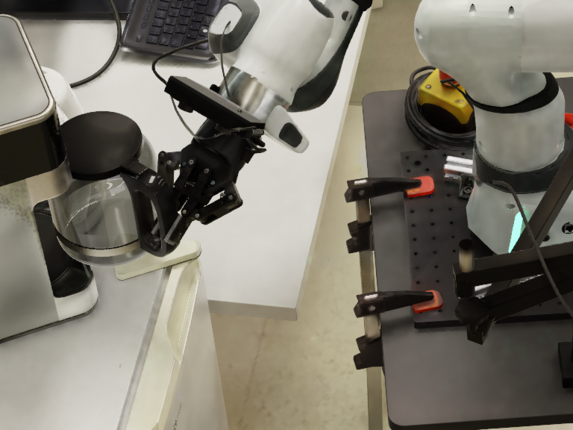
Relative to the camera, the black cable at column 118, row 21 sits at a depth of 3.34 m.
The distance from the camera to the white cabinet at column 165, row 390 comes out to 2.71 m.
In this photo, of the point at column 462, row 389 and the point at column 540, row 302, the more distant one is the point at column 462, row 389.
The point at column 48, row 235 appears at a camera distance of 2.84 m.
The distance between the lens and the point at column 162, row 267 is 2.85 m.
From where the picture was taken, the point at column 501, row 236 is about 2.78 m away.
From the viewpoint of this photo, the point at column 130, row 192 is 2.69 m away.
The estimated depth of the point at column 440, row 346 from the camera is 2.76 m.
